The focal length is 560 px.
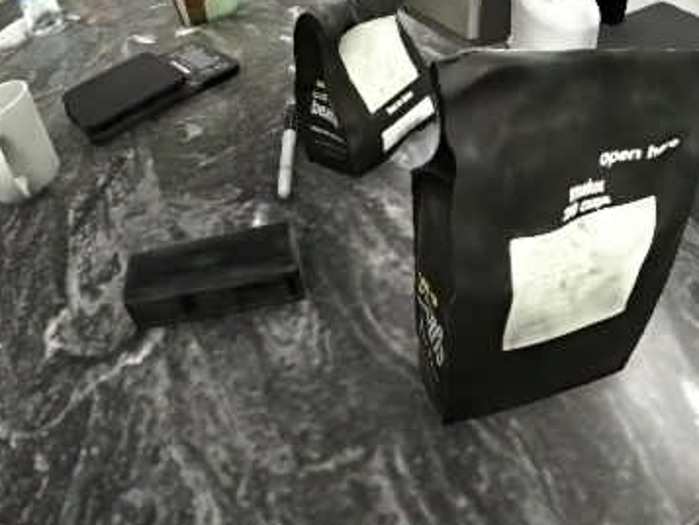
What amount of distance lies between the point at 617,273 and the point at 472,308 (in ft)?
0.234

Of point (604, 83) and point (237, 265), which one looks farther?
point (237, 265)

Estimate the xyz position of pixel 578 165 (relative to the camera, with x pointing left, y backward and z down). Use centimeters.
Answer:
(-9.2, -21.1, -3.9)

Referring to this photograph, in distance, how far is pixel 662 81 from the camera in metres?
0.188

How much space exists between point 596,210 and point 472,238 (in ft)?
0.201

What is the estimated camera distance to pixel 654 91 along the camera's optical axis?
0.191 meters

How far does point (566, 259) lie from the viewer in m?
0.224

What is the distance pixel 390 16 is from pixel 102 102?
0.331 meters

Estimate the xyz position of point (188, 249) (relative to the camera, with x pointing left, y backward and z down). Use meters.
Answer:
(0.113, -0.382, -0.008)

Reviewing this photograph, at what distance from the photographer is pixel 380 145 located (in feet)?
1.482

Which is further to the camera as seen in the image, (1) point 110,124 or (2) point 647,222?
(1) point 110,124

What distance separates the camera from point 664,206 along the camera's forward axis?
0.716 feet

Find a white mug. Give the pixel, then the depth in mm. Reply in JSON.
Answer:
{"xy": [34, 163], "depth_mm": 495}

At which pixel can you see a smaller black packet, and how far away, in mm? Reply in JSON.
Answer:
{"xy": [367, 120], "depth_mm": 435}

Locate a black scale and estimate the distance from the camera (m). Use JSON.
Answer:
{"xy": [155, 85], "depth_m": 0.572}

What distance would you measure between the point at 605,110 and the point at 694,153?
0.163ft

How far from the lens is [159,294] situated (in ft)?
1.169

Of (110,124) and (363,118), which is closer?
(363,118)

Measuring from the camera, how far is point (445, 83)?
0.179 metres

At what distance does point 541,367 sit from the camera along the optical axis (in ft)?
0.880

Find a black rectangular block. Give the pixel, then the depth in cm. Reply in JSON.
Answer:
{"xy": [253, 261], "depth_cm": 36.7}
